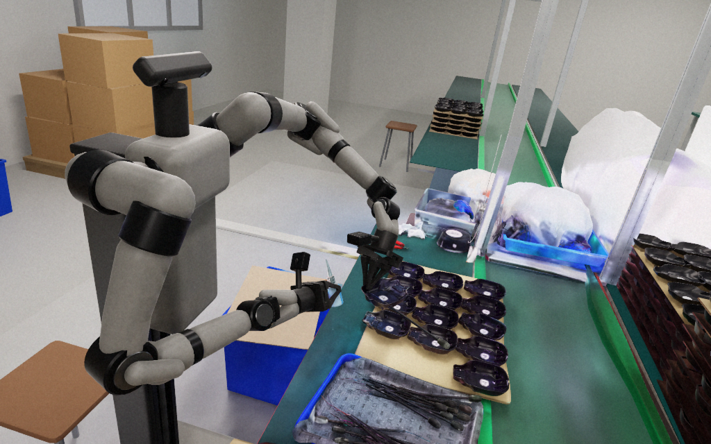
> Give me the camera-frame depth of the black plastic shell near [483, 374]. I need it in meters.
Relative to the camera, the black plastic shell near [483, 374] sits at a depth of 1.08 m.
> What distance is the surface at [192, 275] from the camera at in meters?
Measured from the camera, the surface at [192, 275] is 0.94 m away.
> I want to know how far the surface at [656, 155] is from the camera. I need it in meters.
The surface at [656, 155] appears at a camera distance of 1.40 m.
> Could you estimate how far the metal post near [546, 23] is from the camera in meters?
As far as I can tell, the metal post near [546, 23] is 1.33 m from the camera.
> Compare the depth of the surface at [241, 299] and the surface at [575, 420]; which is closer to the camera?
The nearer to the camera, of the surface at [241, 299] and the surface at [575, 420], is the surface at [575, 420].
